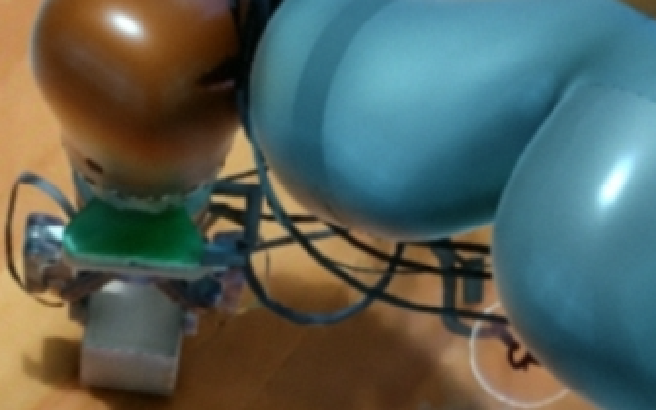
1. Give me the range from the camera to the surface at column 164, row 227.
326 centimetres
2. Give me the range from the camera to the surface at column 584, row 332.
282 centimetres
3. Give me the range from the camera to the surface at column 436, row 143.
294 centimetres
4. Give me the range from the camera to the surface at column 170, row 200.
323 centimetres
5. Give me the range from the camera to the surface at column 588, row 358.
283 centimetres
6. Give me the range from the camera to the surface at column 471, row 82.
294 centimetres
